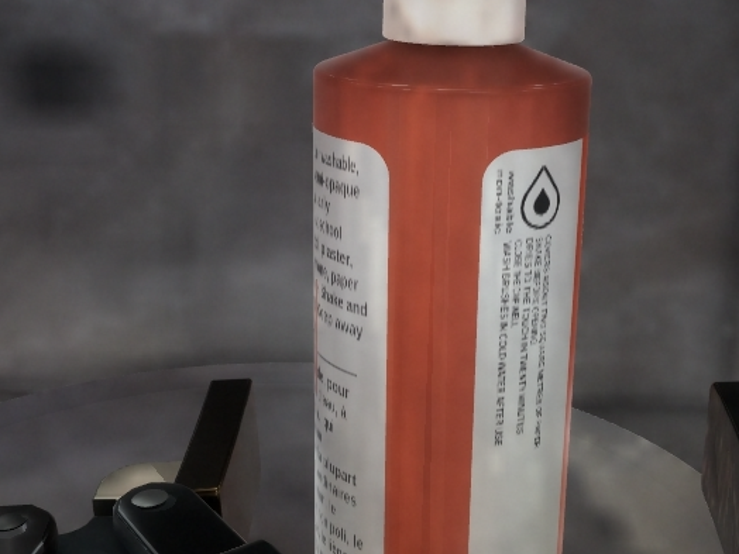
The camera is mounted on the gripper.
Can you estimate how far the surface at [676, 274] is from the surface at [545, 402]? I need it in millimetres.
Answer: 222 millimetres
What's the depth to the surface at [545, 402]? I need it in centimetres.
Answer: 22.2 centimetres
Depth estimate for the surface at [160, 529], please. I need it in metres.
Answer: 0.161 metres
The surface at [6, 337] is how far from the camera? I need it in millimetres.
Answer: 451 millimetres
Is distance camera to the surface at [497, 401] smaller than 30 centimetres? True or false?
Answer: true
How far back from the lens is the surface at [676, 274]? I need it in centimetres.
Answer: 42.8 centimetres
